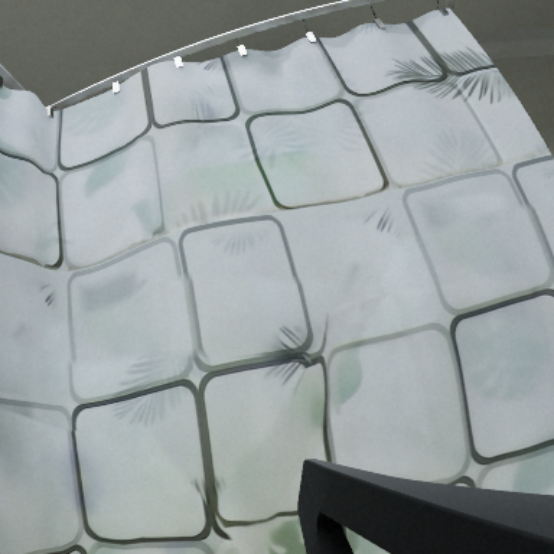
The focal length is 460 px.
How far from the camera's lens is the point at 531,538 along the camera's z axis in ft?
0.112

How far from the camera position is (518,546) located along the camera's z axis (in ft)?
0.117

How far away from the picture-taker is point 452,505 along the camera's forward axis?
0.161 ft

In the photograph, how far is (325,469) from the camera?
85mm

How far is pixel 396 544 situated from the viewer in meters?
0.057

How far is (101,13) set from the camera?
1578mm

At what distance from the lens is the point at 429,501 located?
0.172 ft
